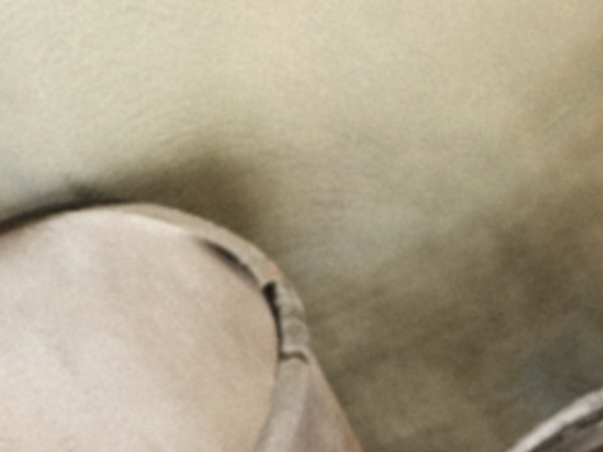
Question: Find the depth of the surface at (98, 450). Answer in m. A rough figure will do. Just the number.
Answer: 1.8

Question: Find the depth of the surface at (273, 421). Answer in m. A rough figure will do. Just the number.
Answer: 1.6

Question: Find the depth of the surface at (341, 15). Answer in m. A rough figure will do. Just the number.
Answer: 1.7

Question: Find the depth of the surface at (356, 249). Answer in m. A rough figure will do. Just the number.
Answer: 1.8

Question: Find the depth of the surface at (305, 246). Answer in m. A rough figure will do. Just the number.
Answer: 1.8

